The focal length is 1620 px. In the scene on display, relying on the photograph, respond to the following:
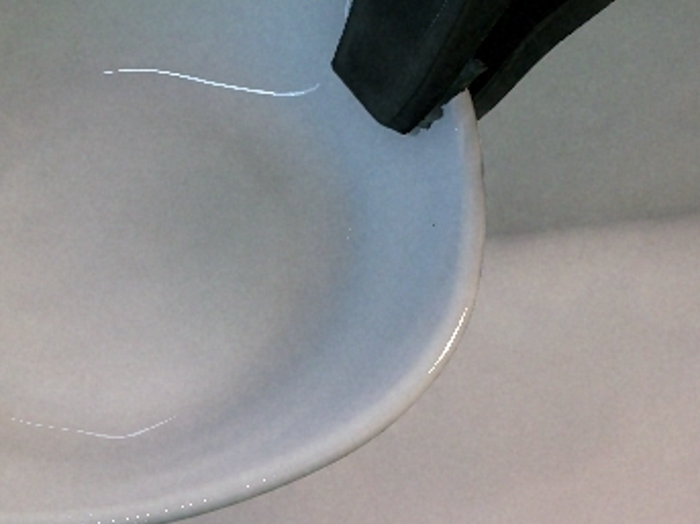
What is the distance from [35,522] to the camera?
23.0 cm

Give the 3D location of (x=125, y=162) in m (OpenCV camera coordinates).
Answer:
(-0.041, -0.018, 0.297)

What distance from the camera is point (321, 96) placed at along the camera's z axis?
29.2cm

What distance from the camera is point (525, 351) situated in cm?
45.1

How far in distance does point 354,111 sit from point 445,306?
57mm

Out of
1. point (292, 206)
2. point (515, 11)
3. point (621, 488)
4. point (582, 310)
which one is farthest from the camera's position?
point (582, 310)

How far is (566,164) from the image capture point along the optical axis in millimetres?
449

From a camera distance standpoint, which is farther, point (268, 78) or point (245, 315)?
point (268, 78)

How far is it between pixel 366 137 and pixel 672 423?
0.186 m

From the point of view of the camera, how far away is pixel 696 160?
0.453 meters

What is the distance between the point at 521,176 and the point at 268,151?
0.167 m

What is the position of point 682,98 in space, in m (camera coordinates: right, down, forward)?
(0.088, -0.043, 0.433)

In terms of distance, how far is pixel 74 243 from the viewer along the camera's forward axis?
0.947 ft

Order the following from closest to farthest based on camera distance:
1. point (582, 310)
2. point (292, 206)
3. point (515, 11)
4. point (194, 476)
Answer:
point (194, 476), point (515, 11), point (292, 206), point (582, 310)

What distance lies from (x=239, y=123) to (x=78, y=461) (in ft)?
0.243

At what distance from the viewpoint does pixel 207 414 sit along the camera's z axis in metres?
0.265

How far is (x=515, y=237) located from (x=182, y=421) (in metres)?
0.219

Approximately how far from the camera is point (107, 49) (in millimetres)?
305

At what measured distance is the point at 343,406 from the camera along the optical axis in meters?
0.237

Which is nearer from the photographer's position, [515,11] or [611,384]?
[515,11]

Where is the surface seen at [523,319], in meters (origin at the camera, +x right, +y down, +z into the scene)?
(0.048, 0.016, 0.457)

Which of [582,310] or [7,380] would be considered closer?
[7,380]
